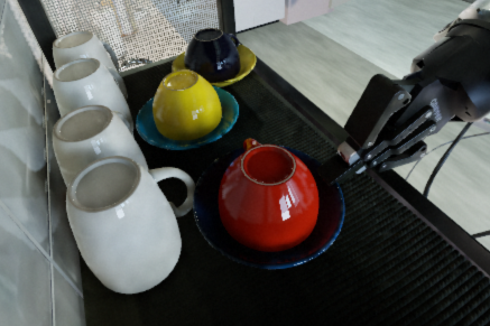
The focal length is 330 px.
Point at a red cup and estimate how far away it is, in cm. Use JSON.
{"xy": [264, 197], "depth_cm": 25.6}
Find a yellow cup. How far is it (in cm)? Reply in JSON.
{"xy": [199, 106], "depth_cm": 39.8}
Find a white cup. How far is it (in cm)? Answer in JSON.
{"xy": [107, 217], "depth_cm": 23.1}
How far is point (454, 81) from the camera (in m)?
0.258
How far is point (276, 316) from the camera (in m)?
0.261
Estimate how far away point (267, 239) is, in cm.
26.7
